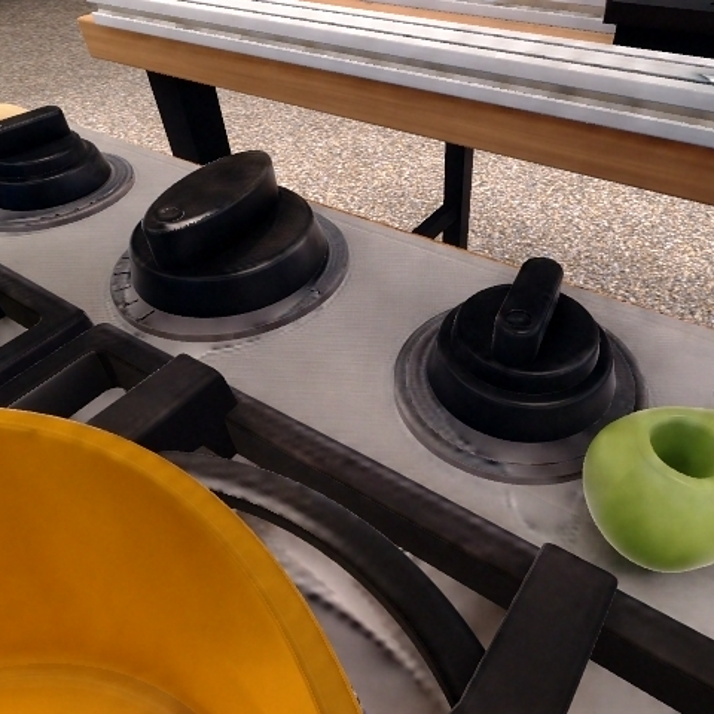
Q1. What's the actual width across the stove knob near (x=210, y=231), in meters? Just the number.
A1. 0.046

